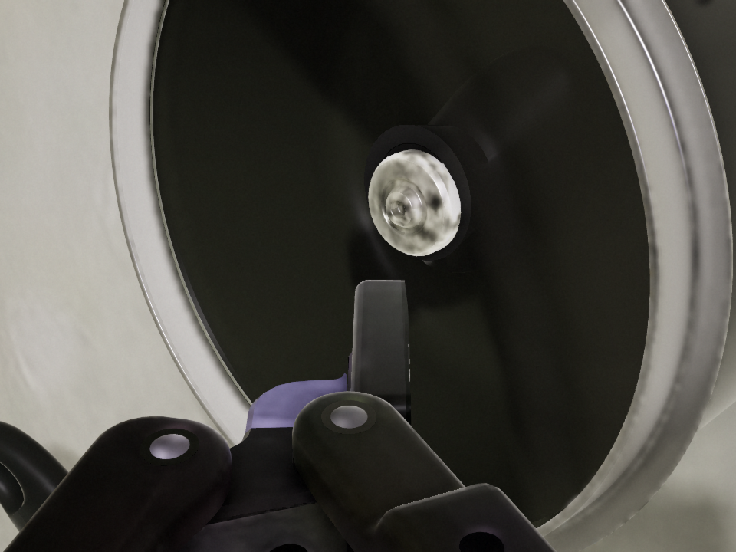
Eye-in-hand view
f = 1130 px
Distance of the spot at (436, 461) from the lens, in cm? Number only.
11.1
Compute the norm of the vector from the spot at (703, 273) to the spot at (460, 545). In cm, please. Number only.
9.7
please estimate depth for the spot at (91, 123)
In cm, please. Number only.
40.7
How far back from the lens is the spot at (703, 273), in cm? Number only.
17.5
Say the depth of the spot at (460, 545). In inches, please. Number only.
3.6
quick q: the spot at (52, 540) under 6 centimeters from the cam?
No
